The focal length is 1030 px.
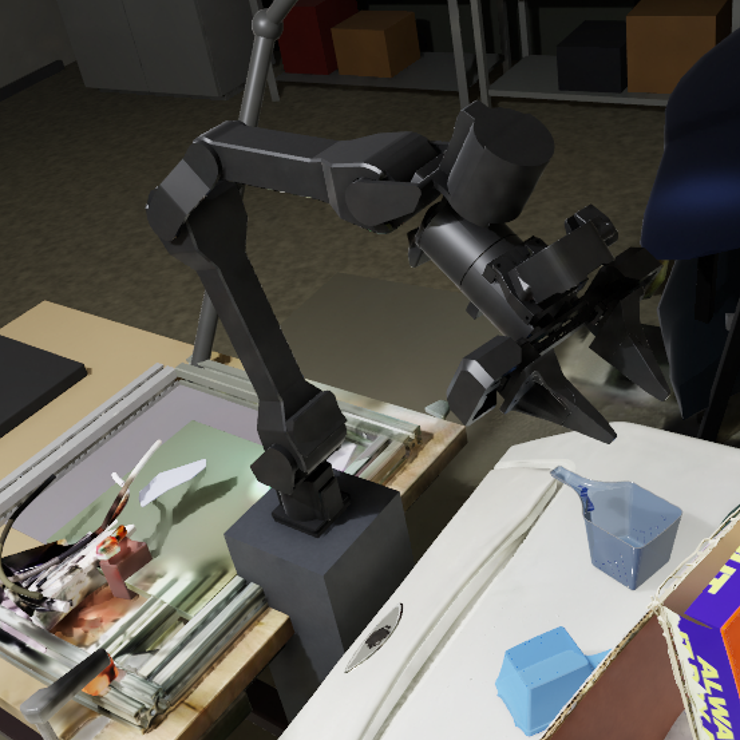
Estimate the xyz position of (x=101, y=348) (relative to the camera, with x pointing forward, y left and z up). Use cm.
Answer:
(169.1, 43.8, 3.5)

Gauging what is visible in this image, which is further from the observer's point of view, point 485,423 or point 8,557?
point 485,423

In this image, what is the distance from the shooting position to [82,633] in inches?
46.23

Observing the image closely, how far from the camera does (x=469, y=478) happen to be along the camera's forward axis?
243.5 cm

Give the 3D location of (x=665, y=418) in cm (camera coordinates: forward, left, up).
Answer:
(249.2, -72.0, -11.7)

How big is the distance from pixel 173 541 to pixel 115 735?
0.25 m

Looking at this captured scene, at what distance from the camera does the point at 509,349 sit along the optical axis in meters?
0.68

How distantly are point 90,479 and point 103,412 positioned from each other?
0.393 ft

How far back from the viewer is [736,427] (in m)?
2.42

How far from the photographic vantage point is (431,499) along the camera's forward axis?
239.6 centimetres

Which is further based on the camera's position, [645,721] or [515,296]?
[515,296]

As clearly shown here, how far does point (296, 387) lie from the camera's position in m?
1.02

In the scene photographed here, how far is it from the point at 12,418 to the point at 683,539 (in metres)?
1.00

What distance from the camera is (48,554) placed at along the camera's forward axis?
1215 millimetres

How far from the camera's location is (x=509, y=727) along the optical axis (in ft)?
2.71

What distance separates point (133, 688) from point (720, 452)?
0.65 m
